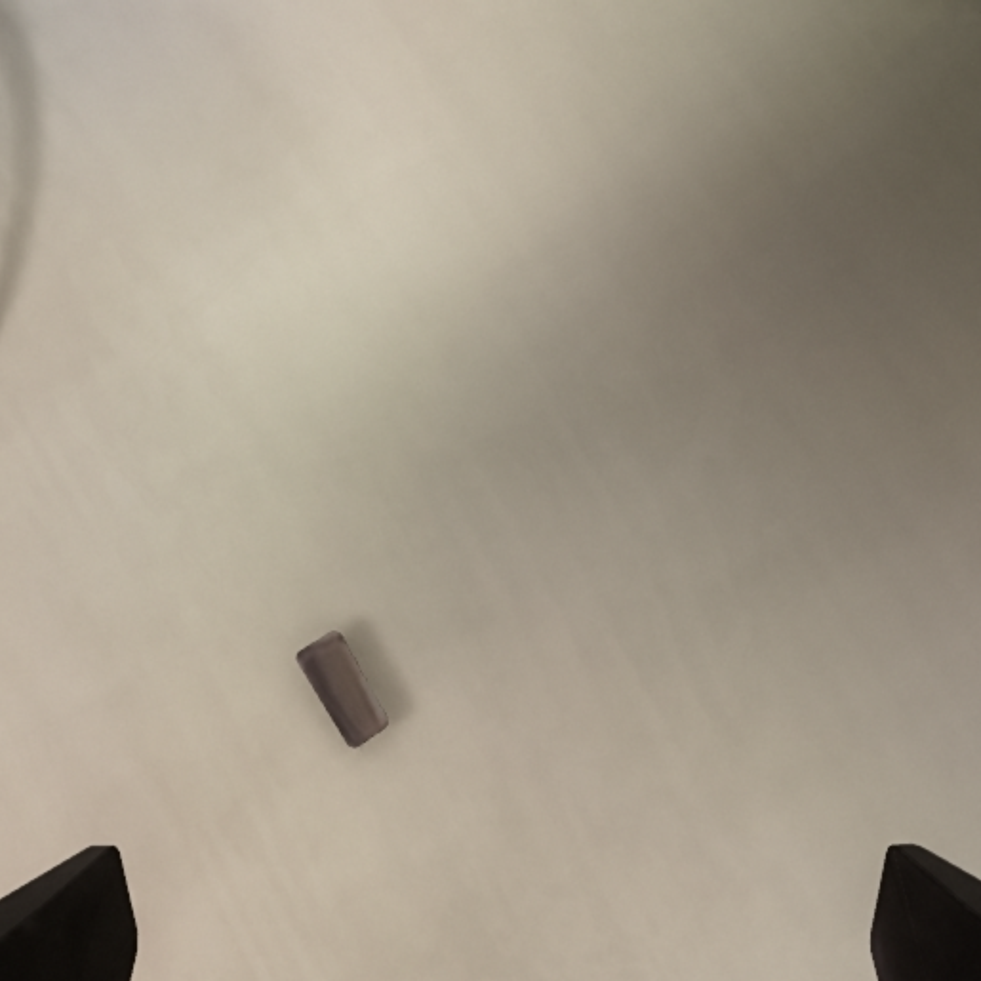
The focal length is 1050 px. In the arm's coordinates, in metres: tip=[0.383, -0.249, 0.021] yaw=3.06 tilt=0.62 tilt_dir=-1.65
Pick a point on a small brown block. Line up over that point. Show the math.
Small brown block: at (366, 717)
Going straight down, the gripper lands at: (498, 840)
Gap right in the image ≈ -0.023 m
Gap up in the image ≈ 0.021 m
Image right, in the arm's axes = (cos(yaw), sin(yaw)) = (cos(3.06), sin(3.06)) = (-0.997, 0.082)
Image up, in the arm's axes = (-sin(yaw), cos(yaw)) = (-0.082, -0.997)
Move = gap right × image right + gap up × image up = -0.023 × (-0.997, 0.082) + 0.021 × (-0.082, -0.997) = (0.021, -0.023) m
Target = tip + move = (0.383, -0.249) + (0.021, -0.023) = (0.404, -0.272) m
Length of the move = √(0.021² + (-0.023)²) = 0.031 m
Lined up already (within 0.02 m)? 0.031 ≥ 0.02, so no
